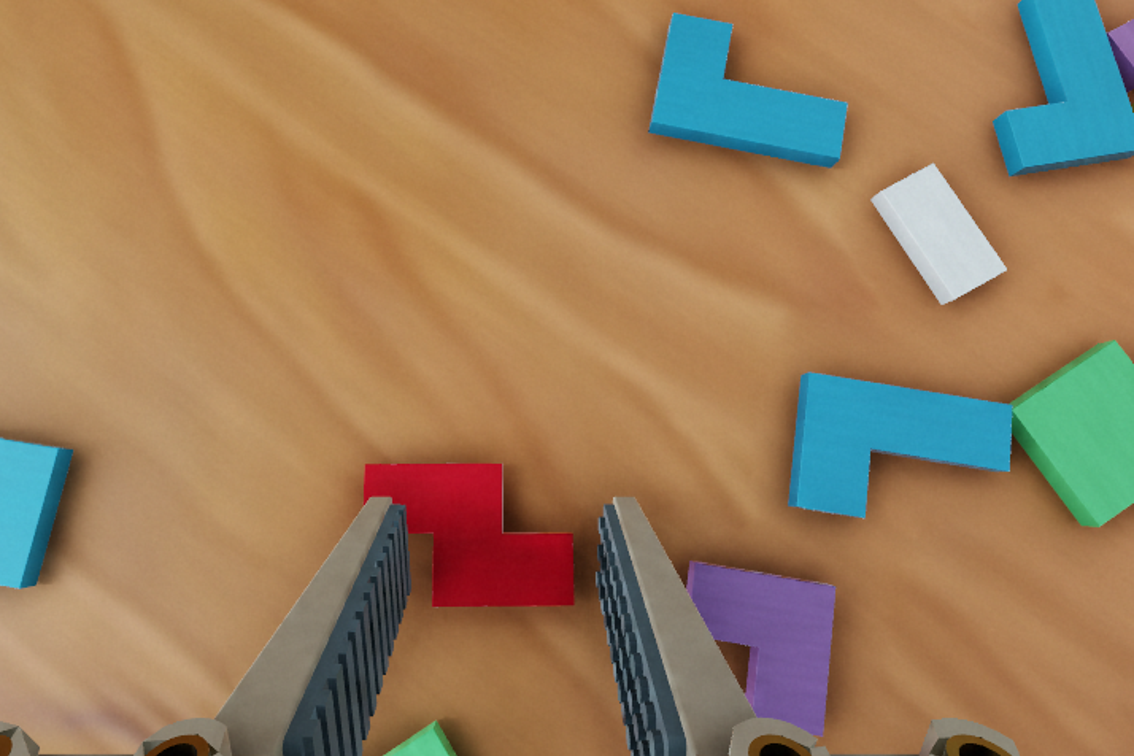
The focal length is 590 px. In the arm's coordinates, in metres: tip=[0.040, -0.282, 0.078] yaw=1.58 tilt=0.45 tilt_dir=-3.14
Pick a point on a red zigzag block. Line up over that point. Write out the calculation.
Red zigzag block: pixel (462, 510)
Spot straight below the gripper: (504, 541)
Gap right in the image ~ -0.009 m
Gap up in the image ~ 0.007 m
Image right, in the arm's axes = (cos(yaw), sin(yaw)) = (cos(1.58), sin(1.58)) = (-0.009, 1.000)
Image up, in the arm's axes = (-sin(yaw), cos(yaw)) = (-1.000, -0.009)
Move = gap right * image right + gap up * image up = -0.009 * (-0.009, 1.000) + 0.007 * (-1.000, -0.009) = (-0.007, -0.009) m
Goal = tip + move = (0.040, -0.282) + (-0.007, -0.009) = (0.033, -0.291) m
Length of the move = sqrt((-0.007)**2 + (-0.009)**2) = 0.011 m
Lined up to begin with (within 0.02 m)? 0.011 < 0.02, so yes
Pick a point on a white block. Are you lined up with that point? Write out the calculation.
White block: pixel (926, 242)
Spot straight below the gripper: (504, 541)
Gap right in the image ~ 0.097 m
Gap up in the image ~ 0.066 m
Image right, in the arm's axes = (cos(yaw), sin(yaw)) = (cos(1.58), sin(1.58)) = (-0.009, 1.000)
Image up, in the arm's axes = (-sin(yaw), cos(yaw)) = (-1.000, -0.009)
Move = gap right * image right + gap up * image up = 0.097 * (-0.009, 1.000) + 0.066 * (-1.000, -0.009) = (-0.067, 0.096) m
Goal = tip + move = (0.040, -0.282) + (-0.067, 0.096) = (-0.027, -0.186) m
Length of the move = sqrt((-0.067)**2 + 0.096**2) = 0.117 m
Lined up (within 0.02 m)? 0.117 >= 0.02, so no
